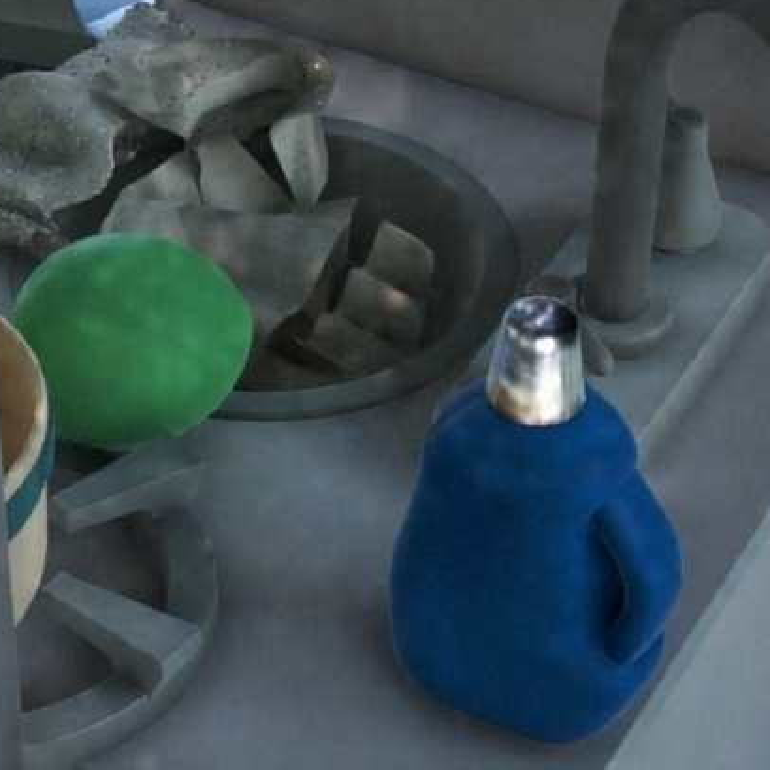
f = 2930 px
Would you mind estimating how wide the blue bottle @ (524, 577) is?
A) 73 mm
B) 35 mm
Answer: A)
